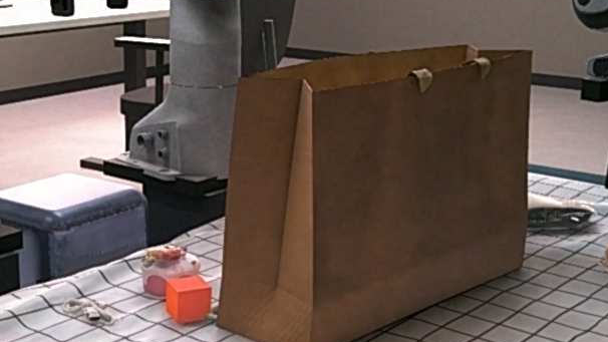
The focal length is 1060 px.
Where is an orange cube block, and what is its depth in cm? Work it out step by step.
Pixel: (186, 301)
Opposite edges: (166, 302), (211, 296)
Size in pixels = sqrt((211 - 166)^2 + (302 - 296)^2) = 45 px
Real size: about 5.0 cm
Depth = focal length * real size / size in pixels = 1060 * 5.0 / 45 = 117.8 cm
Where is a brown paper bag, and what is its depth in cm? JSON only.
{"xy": [346, 207], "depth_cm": 100.1}
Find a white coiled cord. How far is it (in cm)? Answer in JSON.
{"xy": [91, 311], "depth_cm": 110.1}
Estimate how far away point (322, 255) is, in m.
0.987
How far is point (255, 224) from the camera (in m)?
1.041
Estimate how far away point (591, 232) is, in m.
1.438
